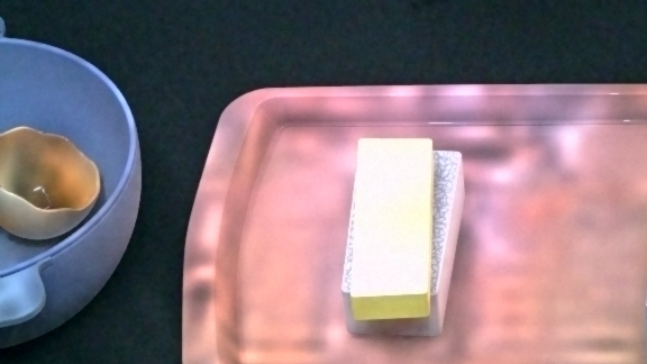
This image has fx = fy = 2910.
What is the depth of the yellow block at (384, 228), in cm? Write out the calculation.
Actual size ≈ 2.6 cm
Edges: (354, 228), (432, 230)
Size in pixels = √((432 − 354)² + (230 − 228)²) = 78 px
Distance = focal length × actual size ÷ size in pixels = 2910 × 2.6 ÷ 78 = 97.0 cm
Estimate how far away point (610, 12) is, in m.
1.095
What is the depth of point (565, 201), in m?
1.024
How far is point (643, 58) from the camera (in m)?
1.075
